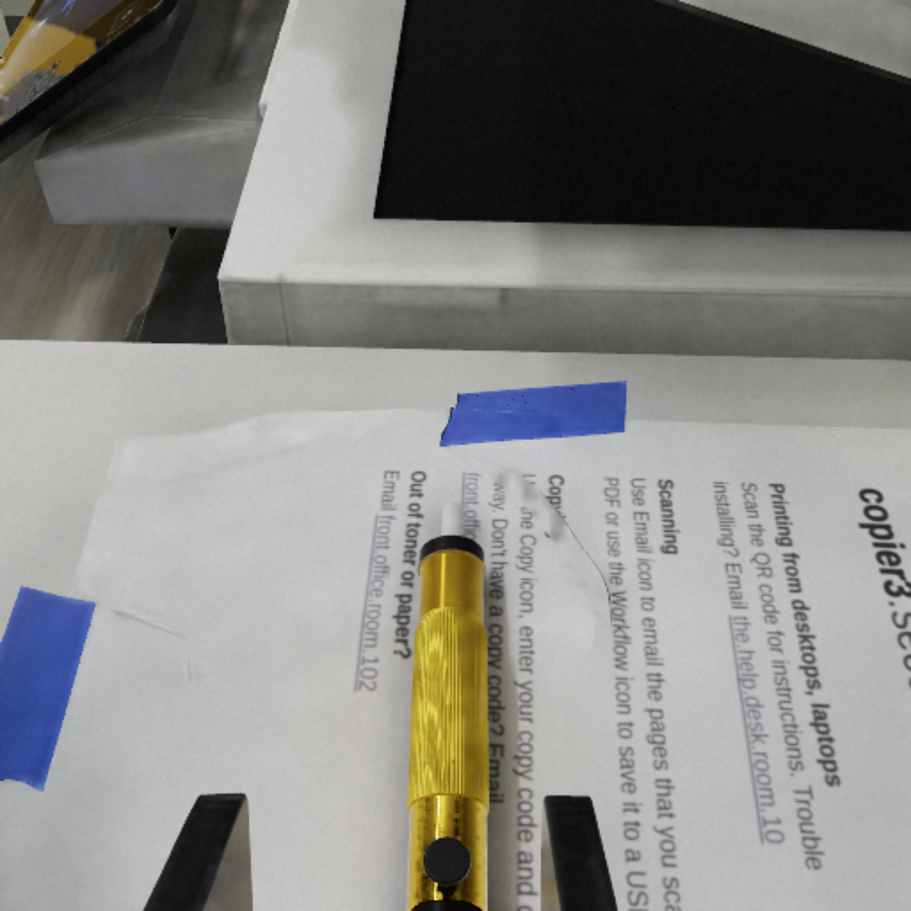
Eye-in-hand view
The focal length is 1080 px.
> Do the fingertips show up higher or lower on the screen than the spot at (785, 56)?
lower
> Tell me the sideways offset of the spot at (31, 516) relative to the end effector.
124 mm left
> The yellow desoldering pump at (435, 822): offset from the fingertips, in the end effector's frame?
4 mm right / 44 mm down / 84 mm forward
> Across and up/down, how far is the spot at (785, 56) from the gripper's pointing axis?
160 mm right / 173 mm up
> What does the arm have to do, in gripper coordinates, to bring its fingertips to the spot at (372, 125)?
26 mm left / 138 mm up / 334 mm forward
